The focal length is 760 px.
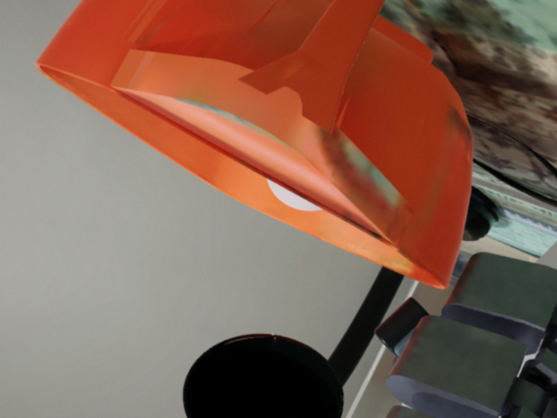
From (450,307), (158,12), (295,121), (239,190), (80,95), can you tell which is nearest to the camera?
(450,307)

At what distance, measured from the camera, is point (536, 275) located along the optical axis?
23.6cm

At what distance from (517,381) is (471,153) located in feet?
0.776

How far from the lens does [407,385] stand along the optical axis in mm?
218

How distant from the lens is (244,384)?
68.3 centimetres

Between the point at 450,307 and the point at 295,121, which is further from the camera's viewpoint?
the point at 295,121

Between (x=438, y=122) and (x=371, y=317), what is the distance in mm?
410

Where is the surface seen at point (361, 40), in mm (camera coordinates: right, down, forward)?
(35, -71, 318)

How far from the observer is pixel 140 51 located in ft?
1.181

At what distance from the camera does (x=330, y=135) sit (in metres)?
0.326

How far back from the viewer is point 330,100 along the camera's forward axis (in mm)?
317

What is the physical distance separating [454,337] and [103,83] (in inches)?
8.76

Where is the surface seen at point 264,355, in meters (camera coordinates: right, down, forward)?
(-0.012, 0.131, 0.676)

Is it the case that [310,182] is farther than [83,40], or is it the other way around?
[83,40]

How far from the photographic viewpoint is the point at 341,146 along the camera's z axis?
1.090 feet

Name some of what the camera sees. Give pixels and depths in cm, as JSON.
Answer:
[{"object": "black power cord", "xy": [513, 184], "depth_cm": 59.8}, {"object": "orange basket", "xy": [204, 49], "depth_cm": 37.4}]

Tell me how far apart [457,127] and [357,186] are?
0.098 metres

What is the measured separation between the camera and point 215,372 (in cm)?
66.3
